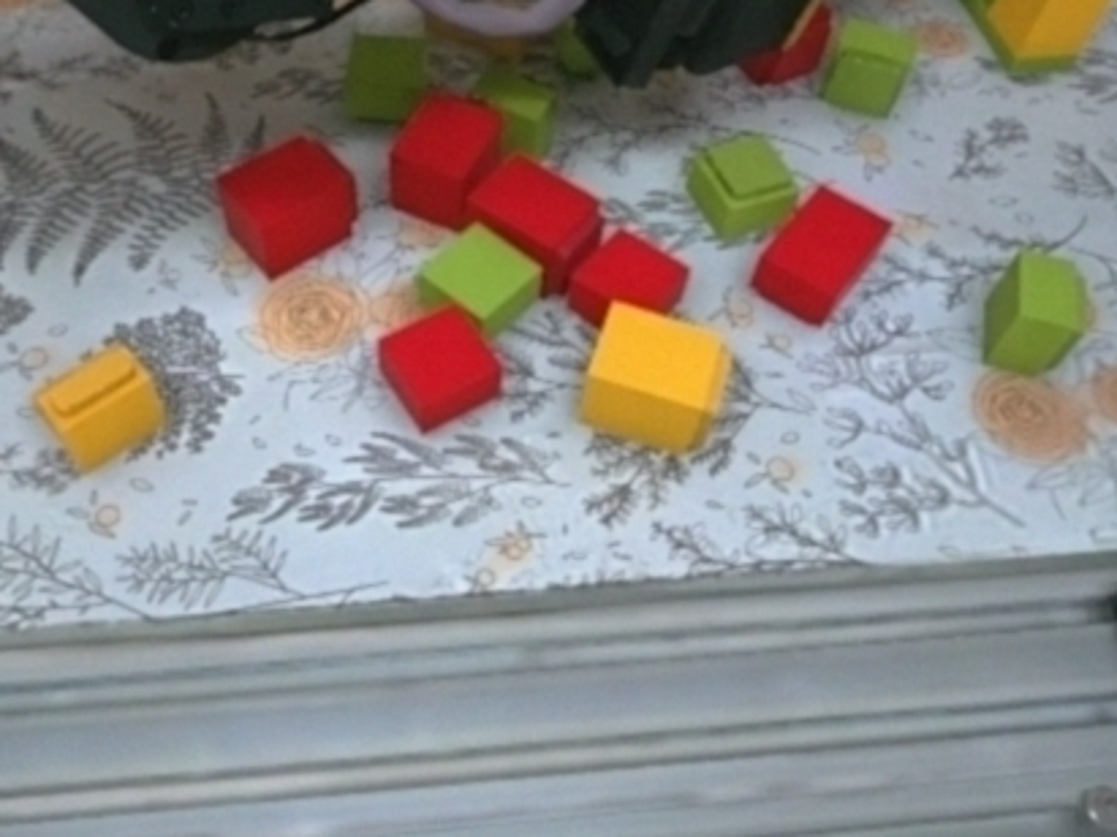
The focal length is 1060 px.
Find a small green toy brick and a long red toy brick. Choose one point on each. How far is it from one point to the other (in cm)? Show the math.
Small green toy brick: pixel (1039, 319), depth ≈ 36.3 cm
Long red toy brick: pixel (805, 278), depth ≈ 38.0 cm
Offset across the image ≈ 7.7 cm
Depth offset = 38.0 − 36.3 = 1.7 cm
Straight-line distance = √(offset across the image² + depth offset²) = √(7.7² + 1.7²) = 7.9 cm
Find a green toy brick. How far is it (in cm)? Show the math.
Pixel: (387, 74)
Edges: (383, 122), (388, 35)
Apparent span = √((388 − 383)² + (122 − 35)²) = 87 px
True span ≈ 3.7 cm
Distance = focal length × true span ÷ apparent span = 1060 × 3.7 ÷ 87 = 45.1 cm
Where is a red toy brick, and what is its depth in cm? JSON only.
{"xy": [544, 199], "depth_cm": 38.8}
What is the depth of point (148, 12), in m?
0.242
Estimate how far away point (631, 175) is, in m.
0.442
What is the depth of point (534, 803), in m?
0.297
